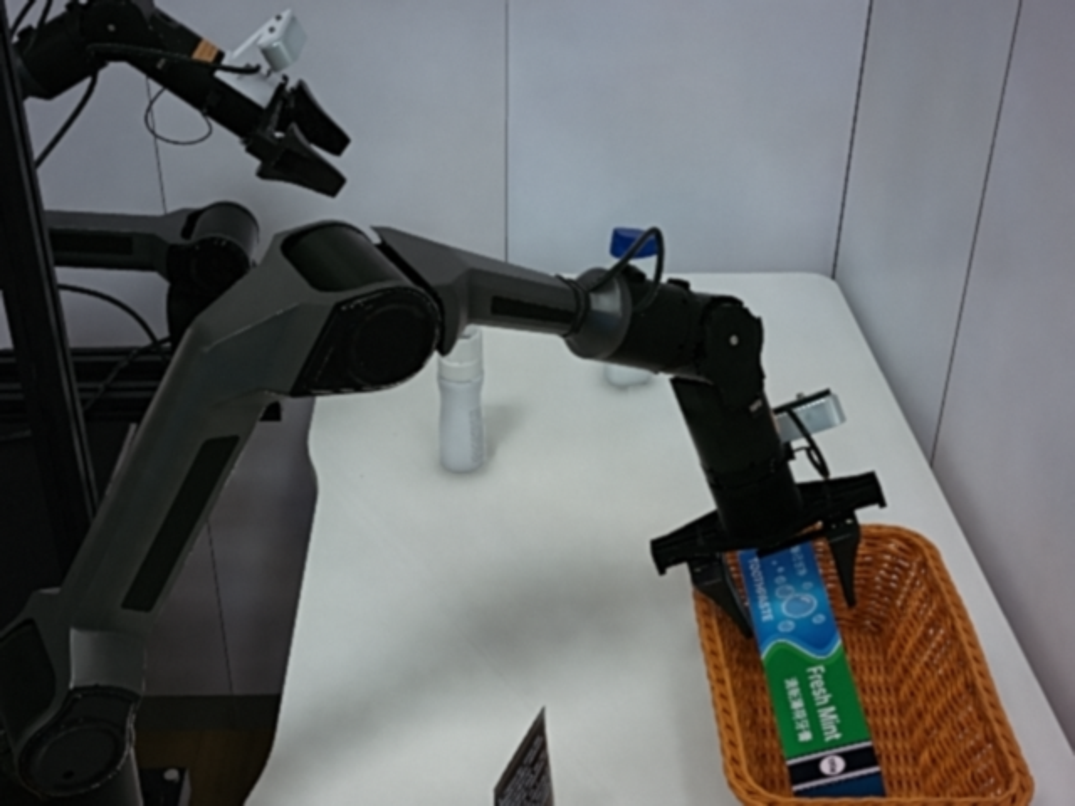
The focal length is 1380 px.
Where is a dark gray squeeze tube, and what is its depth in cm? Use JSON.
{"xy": [534, 769], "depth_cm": 83.9}
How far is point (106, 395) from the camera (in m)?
1.337
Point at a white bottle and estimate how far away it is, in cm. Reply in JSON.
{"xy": [467, 444], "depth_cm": 128.6}
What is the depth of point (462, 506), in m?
1.260
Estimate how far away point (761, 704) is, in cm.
102.1
